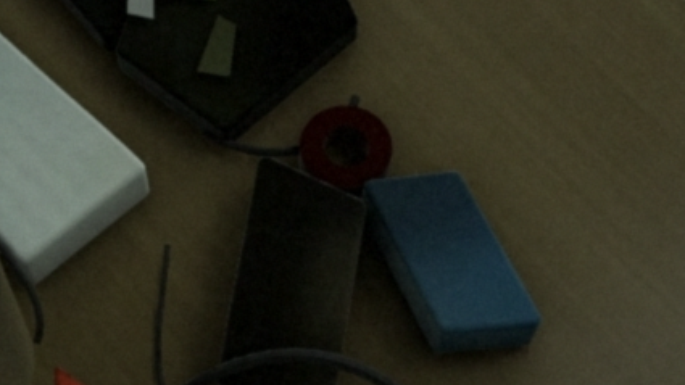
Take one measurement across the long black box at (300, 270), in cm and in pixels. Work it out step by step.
Real span: about 5.7 cm
Endpoints: (238, 259), (354, 281)
Span in pixels = sqrt((354 - 238)^2 + (281 - 259)^2) = 118 px
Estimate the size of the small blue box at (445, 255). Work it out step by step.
Real span: about 9.4 cm
Endpoints: (404, 177), (494, 347)
Span in pixels = sqrt((494 - 404)^2 + (347 - 177)^2) = 192 px
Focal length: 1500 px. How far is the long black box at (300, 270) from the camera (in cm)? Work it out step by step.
Depth = focal length * real span / span in pixels = 1500 * 5.7 / 118 = 72.5 cm
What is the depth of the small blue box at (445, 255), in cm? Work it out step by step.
Depth = focal length * real span / span in pixels = 1500 * 9.4 / 192 = 73.4 cm
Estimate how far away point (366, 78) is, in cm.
80.8
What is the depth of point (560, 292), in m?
0.750
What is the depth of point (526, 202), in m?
0.774
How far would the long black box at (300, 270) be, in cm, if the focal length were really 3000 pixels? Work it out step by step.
Depth = focal length * real span / span in pixels = 3000 * 5.7 / 118 = 144.9 cm
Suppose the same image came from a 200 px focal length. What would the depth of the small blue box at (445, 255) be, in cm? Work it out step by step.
Depth = focal length * real span / span in pixels = 200 * 9.4 / 192 = 9.8 cm
